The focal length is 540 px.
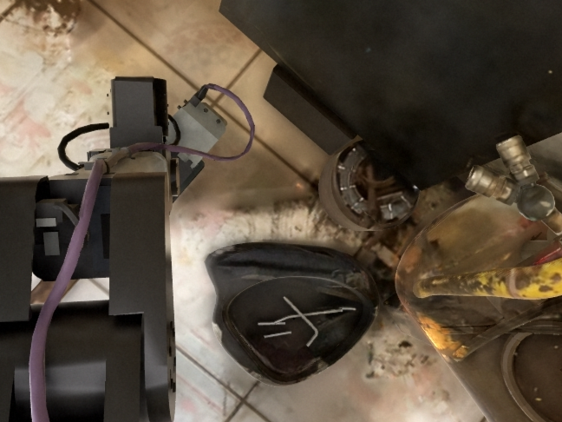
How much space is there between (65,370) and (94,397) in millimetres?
18

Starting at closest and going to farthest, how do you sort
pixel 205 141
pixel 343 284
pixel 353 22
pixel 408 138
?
pixel 353 22
pixel 408 138
pixel 205 141
pixel 343 284

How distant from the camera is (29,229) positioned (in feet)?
0.84

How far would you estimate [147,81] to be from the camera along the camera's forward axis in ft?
1.71

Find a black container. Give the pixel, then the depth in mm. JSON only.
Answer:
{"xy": [266, 313], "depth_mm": 771}

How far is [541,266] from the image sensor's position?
1.121 ft

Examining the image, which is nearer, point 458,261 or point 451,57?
point 451,57

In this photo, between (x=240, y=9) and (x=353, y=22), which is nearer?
(x=353, y=22)

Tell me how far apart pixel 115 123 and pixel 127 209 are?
12.23 inches

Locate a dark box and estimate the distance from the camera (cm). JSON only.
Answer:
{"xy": [280, 85], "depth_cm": 69.6}

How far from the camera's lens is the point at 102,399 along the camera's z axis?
0.25 meters

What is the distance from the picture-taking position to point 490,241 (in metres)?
0.54

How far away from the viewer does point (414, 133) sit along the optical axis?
59.2 cm

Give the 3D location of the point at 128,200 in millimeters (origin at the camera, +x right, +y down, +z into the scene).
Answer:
(-74, -5, 265)

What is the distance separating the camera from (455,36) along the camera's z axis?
43.8 centimetres

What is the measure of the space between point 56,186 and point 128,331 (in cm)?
9.0

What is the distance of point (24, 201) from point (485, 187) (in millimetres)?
367

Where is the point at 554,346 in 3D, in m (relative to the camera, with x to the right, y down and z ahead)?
(0.268, 0.132, 0.537)

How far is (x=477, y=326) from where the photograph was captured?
55.1 cm
